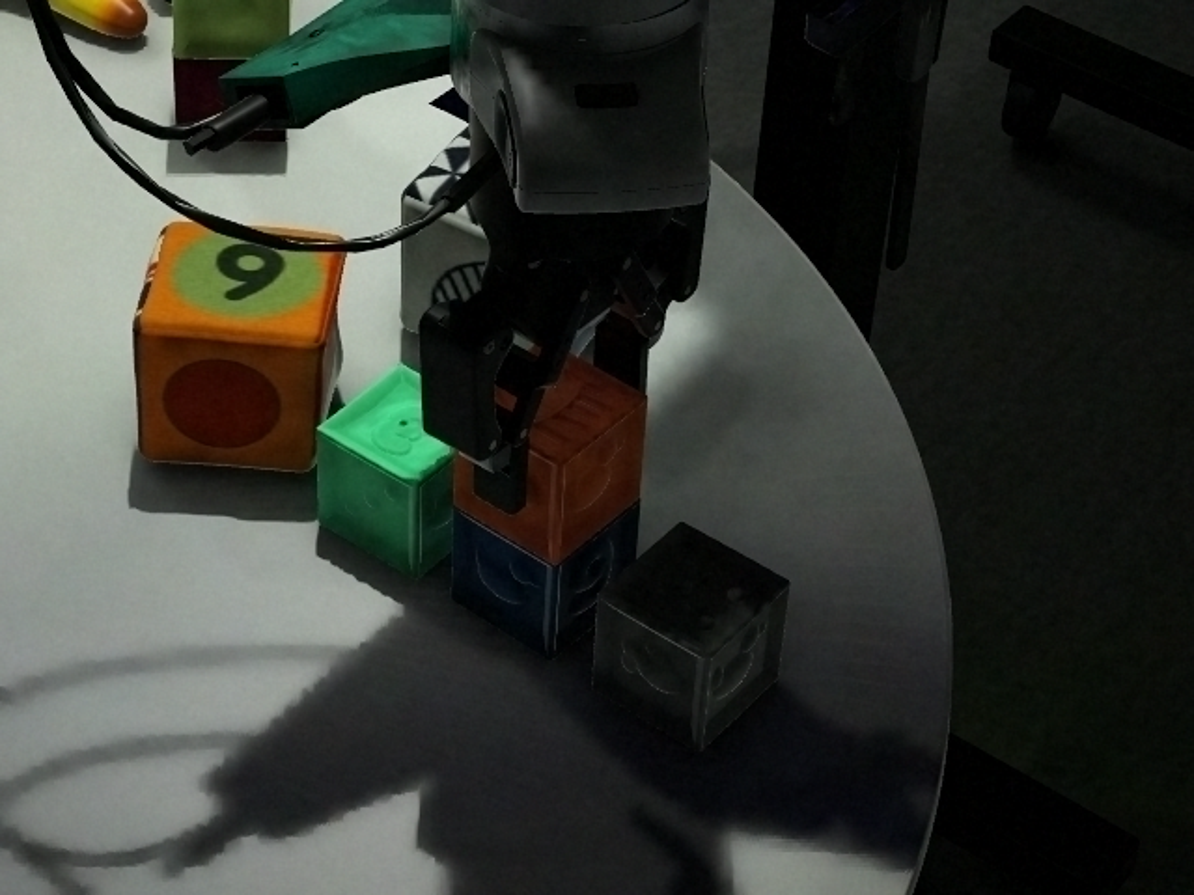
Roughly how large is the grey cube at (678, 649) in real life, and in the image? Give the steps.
Physical size: about 7.6 cm
Edges: (638, 717), (737, 552)
Apparent size = sqrt((737 - 638)^2 + (717 - 552)^2) = 192 px
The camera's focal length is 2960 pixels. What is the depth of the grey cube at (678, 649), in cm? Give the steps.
Distance = focal length * physical size / apparent size = 2960 * 7.6 / 192 = 117.2 cm
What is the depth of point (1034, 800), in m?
1.985
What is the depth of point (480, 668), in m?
1.178
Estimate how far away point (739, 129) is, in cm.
275.8
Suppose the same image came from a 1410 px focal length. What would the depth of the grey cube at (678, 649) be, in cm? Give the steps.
Distance = focal length * physical size / apparent size = 1410 * 7.6 / 192 = 55.8 cm
